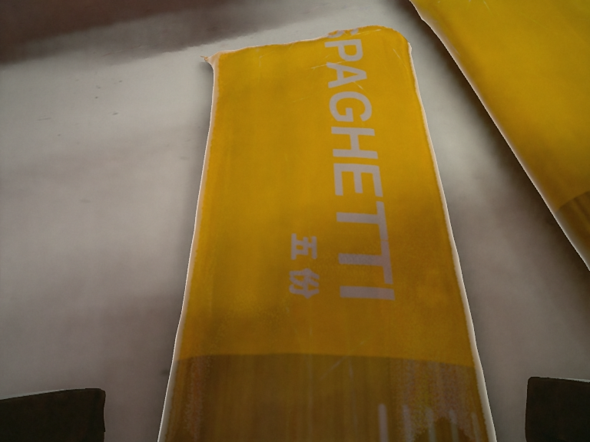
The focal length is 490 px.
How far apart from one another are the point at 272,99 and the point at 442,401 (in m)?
0.114

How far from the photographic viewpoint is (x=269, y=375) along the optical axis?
0.114 m

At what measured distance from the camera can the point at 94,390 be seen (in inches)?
3.77

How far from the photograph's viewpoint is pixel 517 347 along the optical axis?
0.145 meters

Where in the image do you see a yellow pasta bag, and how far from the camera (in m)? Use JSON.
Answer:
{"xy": [340, 199], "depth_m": 0.147}

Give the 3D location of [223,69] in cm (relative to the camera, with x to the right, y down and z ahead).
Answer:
(-2.9, -6.0, 19.4)

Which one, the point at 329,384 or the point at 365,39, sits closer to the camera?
the point at 329,384

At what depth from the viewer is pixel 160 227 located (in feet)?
0.579

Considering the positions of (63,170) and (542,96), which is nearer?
(542,96)

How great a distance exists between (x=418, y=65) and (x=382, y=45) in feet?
0.127

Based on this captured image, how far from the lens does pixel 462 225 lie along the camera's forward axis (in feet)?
0.563

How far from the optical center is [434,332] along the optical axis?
0.415ft

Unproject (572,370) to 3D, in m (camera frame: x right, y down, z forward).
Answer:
(0.080, 0.043, 0.140)

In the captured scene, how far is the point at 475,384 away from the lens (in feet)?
0.400

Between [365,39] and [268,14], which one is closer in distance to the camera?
[365,39]

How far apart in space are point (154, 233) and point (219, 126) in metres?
0.045

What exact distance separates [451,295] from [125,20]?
0.728 ft

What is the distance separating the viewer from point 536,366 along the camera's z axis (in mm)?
141
